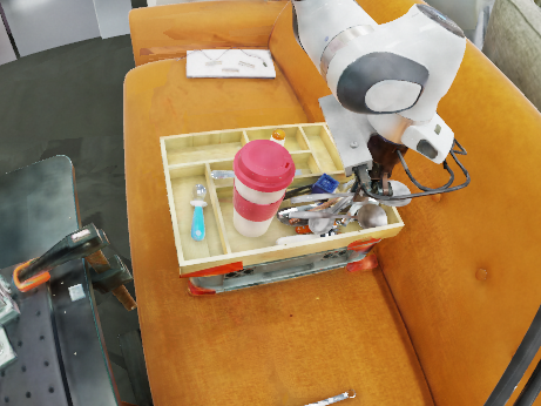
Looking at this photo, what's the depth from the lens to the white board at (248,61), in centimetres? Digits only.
117.9
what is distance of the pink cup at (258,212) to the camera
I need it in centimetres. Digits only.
56.7
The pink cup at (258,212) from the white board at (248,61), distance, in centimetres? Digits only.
80.1
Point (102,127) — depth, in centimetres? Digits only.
155.1
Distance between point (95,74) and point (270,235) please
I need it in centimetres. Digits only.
174.0
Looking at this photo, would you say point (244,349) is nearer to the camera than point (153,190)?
yes
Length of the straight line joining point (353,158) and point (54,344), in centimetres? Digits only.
39.1
